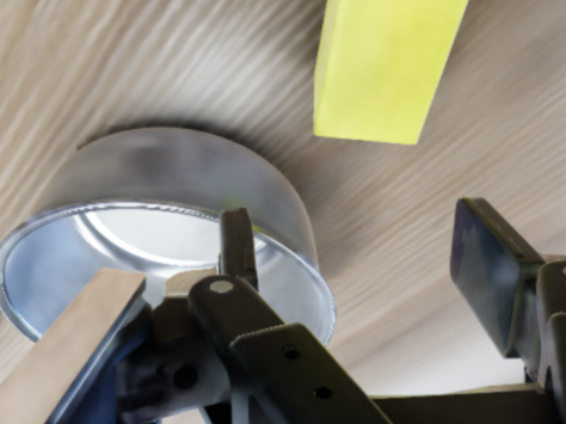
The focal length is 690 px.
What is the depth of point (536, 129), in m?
0.224
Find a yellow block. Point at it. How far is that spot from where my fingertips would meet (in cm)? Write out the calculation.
Where the fingertips would meet: pixel (349, 233), depth ≈ 17.4 cm
Yellow block: pixel (383, 19), depth ≈ 16.4 cm
Ahead = object depth - fingertip depth = 16.4 - 17.4 = -1.0 cm
Right of the fingertips ≈ 0.6 cm
Down from the fingertips ≈ -5.1 cm
Total distance = √(ahead² + right² + down²) = √((-1.0)² + 0.6² + (-5.1)²) = 5.2 cm
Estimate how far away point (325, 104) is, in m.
0.186
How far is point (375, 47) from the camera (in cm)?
17.0
